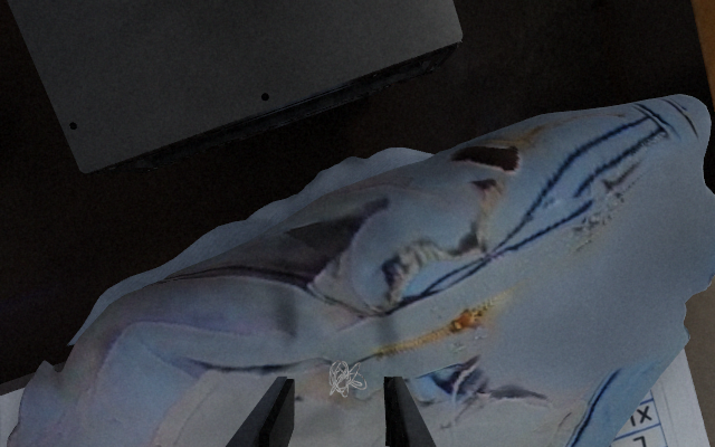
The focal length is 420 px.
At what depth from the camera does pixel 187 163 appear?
94.0 cm

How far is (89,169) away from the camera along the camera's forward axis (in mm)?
535

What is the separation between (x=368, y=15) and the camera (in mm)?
512

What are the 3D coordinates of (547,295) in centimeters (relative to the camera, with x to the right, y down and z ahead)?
(8.0, 3.0, 17.7)

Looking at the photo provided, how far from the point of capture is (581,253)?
175mm

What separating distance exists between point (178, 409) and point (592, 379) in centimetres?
19.1

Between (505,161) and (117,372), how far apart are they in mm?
199

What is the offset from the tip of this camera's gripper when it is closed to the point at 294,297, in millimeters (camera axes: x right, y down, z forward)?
(-21, -37, 21)

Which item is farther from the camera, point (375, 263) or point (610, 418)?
point (610, 418)

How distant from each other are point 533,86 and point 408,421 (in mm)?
953

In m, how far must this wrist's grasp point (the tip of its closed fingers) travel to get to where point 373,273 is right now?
0.05

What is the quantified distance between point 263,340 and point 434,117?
32.36 inches

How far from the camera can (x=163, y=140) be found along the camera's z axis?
1.742 feet

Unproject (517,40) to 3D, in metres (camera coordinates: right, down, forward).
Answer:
(0.348, -0.396, 0.910)

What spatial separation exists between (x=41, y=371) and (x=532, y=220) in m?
0.24

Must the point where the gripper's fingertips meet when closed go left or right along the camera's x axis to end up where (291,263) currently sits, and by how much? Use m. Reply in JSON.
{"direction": "left", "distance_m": 0.023}

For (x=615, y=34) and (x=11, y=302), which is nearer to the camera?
(x=615, y=34)

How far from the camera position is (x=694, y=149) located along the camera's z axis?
18.5 cm

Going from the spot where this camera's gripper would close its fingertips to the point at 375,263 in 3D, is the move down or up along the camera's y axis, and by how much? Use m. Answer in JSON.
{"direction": "up", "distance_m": 0.054}

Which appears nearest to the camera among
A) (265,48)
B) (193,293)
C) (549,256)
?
(549,256)

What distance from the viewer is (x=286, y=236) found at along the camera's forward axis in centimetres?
19.5

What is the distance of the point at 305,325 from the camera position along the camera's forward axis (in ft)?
0.61

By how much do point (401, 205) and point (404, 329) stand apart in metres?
0.05

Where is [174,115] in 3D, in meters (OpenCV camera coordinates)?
(-0.230, -0.135, 0.527)

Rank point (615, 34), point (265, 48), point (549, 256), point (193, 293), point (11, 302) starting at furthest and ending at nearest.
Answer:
point (11, 302) > point (615, 34) > point (265, 48) > point (193, 293) > point (549, 256)

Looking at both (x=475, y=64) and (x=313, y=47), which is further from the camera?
(x=475, y=64)

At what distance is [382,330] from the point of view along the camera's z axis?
0.591ft
